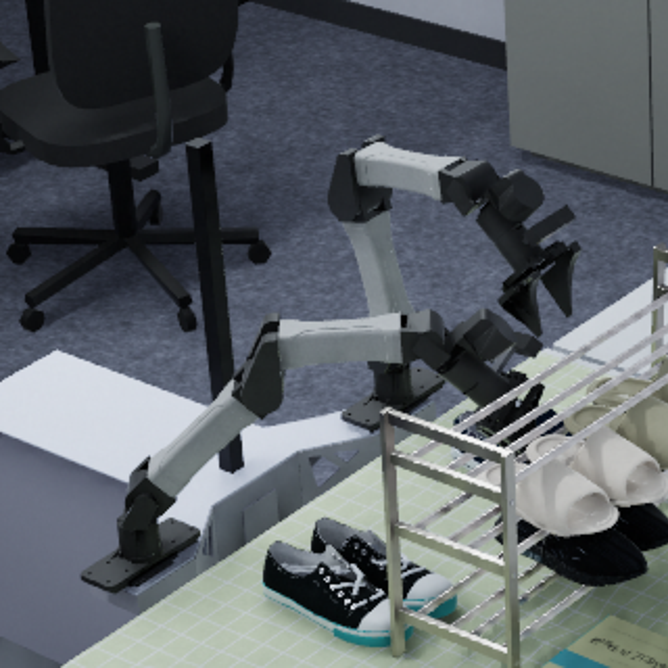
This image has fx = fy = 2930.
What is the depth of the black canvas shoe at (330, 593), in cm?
435.3
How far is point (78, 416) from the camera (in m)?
4.911
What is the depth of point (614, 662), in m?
4.158
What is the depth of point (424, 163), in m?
4.602
